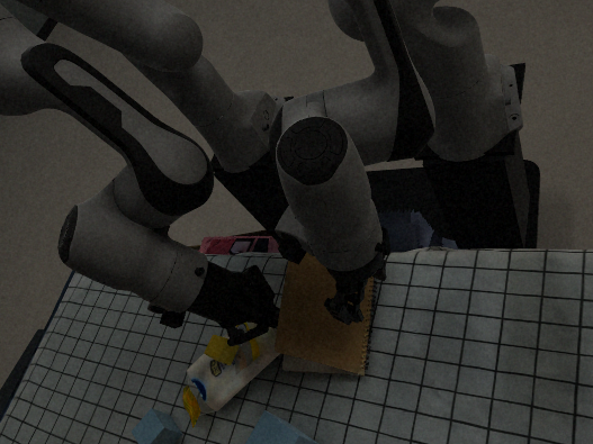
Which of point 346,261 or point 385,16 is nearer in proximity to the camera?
point 385,16

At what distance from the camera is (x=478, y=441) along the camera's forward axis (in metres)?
0.636

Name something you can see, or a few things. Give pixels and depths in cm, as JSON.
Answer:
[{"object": "yellow block", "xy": [227, 354], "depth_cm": 80.2}, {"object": "small light blue block", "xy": [160, 431], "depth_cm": 80.3}]

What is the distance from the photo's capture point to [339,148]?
466mm

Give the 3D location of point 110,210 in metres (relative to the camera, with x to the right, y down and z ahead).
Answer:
(-0.235, -0.014, 0.632)

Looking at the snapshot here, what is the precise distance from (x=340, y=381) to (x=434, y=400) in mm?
147

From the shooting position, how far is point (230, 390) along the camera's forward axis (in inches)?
31.60

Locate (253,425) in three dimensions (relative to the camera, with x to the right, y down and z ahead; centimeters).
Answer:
(-6.8, 32.5, 78.7)

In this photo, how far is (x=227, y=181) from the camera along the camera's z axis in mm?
1186

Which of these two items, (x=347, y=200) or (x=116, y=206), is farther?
(x=116, y=206)

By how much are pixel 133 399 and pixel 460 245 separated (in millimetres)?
763

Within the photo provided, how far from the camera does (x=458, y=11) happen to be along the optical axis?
2.386 ft

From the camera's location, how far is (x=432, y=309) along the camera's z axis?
0.757m

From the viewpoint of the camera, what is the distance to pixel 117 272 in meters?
0.603

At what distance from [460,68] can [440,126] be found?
0.123 metres

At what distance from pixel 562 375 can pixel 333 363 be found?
0.995 feet

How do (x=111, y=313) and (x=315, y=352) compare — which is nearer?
(x=315, y=352)

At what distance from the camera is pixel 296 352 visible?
73.0 cm
